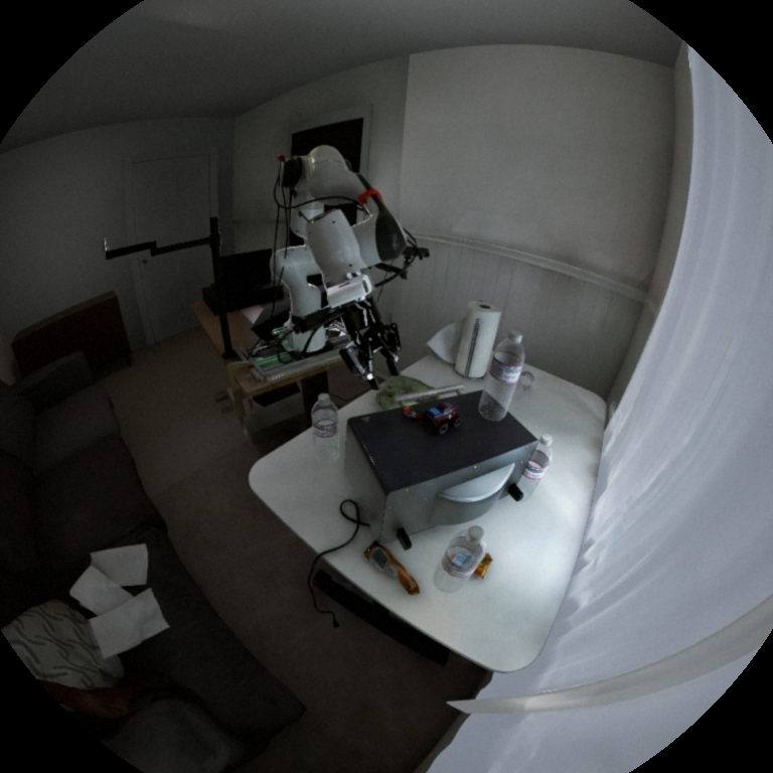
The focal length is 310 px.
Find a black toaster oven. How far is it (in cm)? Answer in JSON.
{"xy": [384, 452], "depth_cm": 55.3}
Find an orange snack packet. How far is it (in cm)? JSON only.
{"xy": [371, 554], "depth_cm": 56.6}
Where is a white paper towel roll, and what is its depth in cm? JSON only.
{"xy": [456, 334], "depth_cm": 122.1}
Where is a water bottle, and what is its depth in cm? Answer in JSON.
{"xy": [457, 568], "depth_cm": 44.4}
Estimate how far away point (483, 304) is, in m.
1.110
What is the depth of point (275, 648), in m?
0.866
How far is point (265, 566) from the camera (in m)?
1.177
